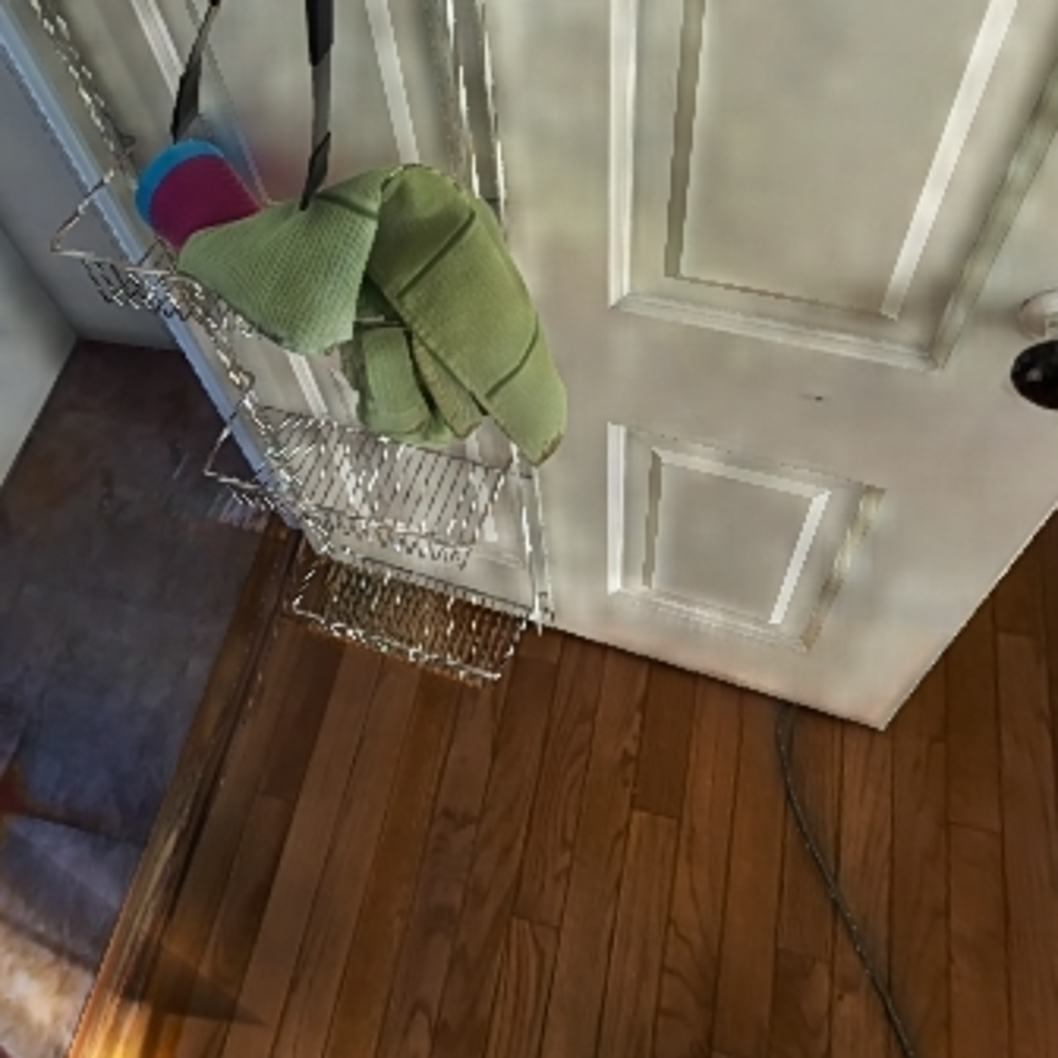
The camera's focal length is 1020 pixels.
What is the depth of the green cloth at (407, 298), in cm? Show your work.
True span ≈ 23.3 cm
Edge pixels: (286, 199), (564, 427)
Span in the image = √((564 − 286)² + (427 − 199)²) = 360 px
Distance = focal length × true span / span in the image = 1020 × 23.3 / 360 = 66.0 cm
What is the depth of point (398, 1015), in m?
1.155
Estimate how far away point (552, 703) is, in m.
1.325
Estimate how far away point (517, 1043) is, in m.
1.122
